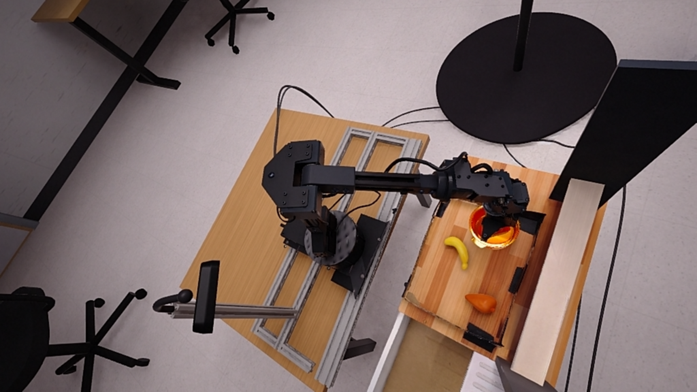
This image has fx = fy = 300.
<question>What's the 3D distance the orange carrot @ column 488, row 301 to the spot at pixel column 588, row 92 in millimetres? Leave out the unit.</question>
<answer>1057</answer>
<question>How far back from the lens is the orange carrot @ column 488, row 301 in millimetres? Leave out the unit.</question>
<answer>548</answer>
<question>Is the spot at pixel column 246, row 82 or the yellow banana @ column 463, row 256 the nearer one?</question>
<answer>yellow banana @ column 463, row 256</answer>
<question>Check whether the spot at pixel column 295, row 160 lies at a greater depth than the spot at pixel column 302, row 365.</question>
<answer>no</answer>
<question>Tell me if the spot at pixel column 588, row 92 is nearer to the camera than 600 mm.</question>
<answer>no</answer>
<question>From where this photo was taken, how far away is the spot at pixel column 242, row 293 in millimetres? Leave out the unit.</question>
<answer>818</answer>
